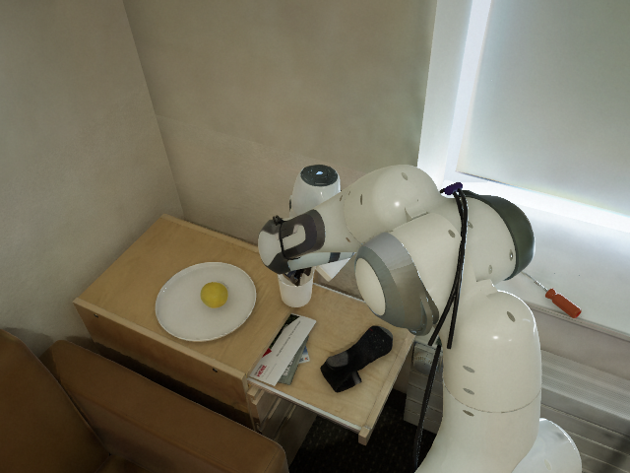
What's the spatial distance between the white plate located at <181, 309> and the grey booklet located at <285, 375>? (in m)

~0.34 metres.

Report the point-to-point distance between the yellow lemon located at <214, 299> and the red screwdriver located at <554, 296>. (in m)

~0.86 metres.

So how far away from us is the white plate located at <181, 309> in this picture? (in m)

~1.49 metres.

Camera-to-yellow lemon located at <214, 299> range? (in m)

~1.45 metres.

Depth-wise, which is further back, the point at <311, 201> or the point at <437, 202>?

The point at <311, 201>.

